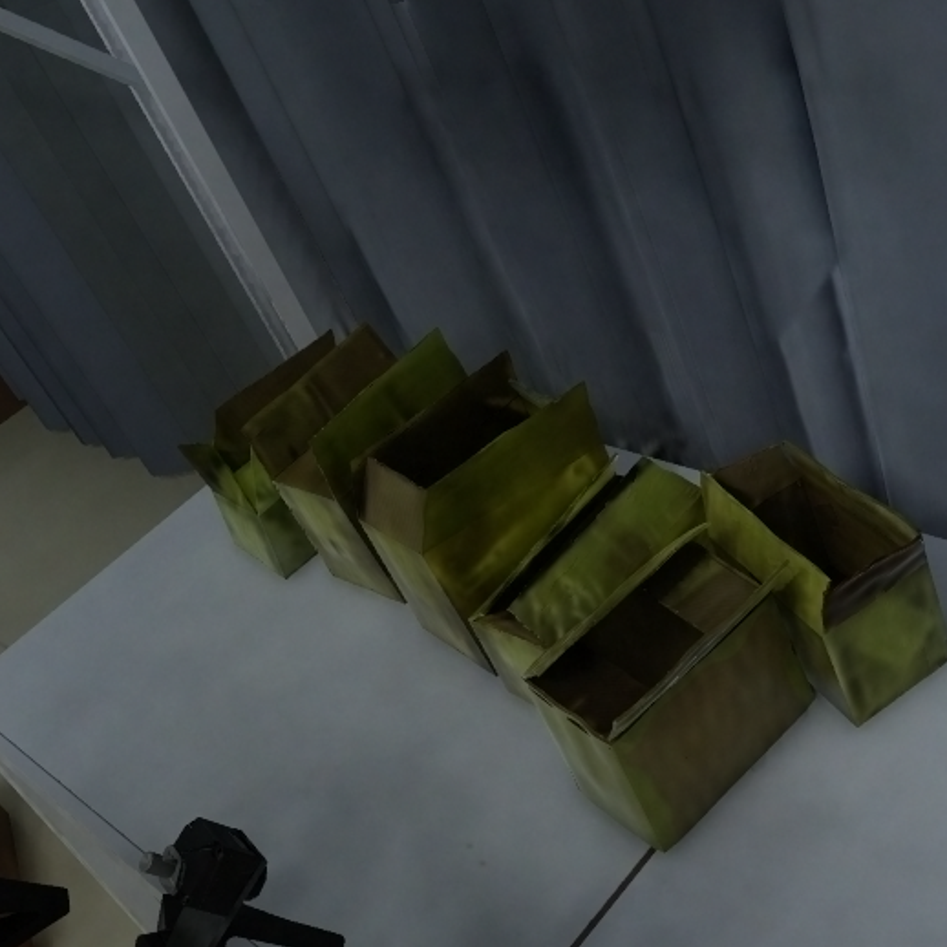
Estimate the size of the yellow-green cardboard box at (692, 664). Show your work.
True size: about 18.7 cm
Opposite edges: (575, 782), (780, 577)
Apparent size = sqrt((780 - 575)^2 + (782 - 577)^2) = 290 px
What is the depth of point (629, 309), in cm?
115.2
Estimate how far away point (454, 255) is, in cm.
128.7
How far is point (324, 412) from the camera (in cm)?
110.9
